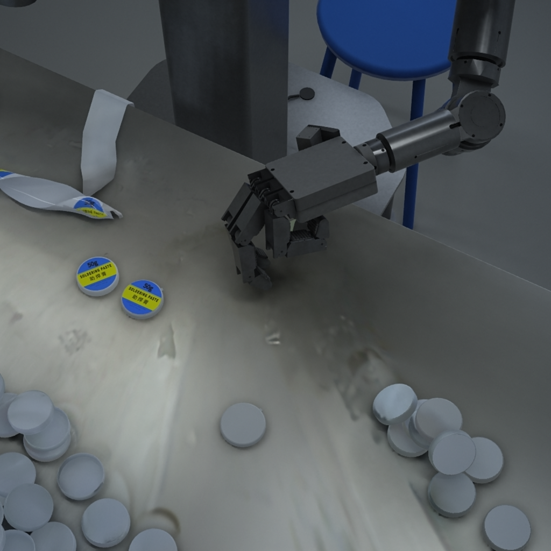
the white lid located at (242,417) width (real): 52 millimeters
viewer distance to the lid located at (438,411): 1145 millimeters
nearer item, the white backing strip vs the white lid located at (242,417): the white lid
